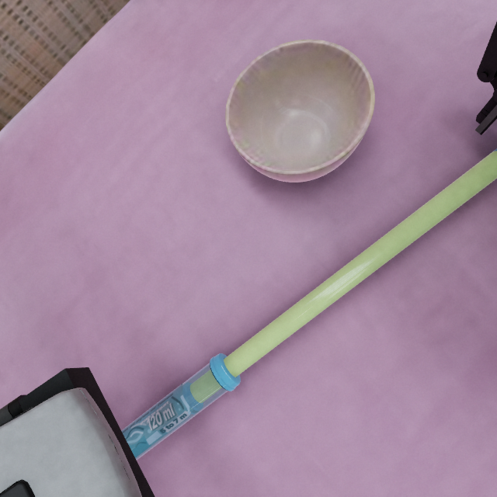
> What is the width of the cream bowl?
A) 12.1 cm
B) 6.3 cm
A
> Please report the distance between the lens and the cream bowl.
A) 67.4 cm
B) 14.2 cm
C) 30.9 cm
C
